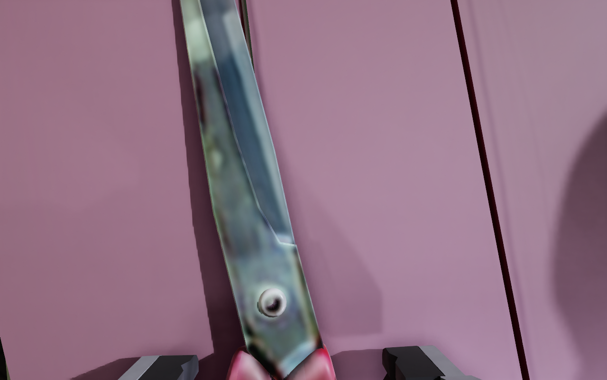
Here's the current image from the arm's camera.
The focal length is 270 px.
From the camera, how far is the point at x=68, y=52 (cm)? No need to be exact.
8
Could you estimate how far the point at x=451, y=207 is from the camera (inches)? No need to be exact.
4
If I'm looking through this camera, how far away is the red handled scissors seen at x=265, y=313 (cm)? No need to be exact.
8
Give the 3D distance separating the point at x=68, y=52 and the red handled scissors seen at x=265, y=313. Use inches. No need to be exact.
4
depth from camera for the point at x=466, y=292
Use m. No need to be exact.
0.09
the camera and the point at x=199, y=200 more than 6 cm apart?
yes
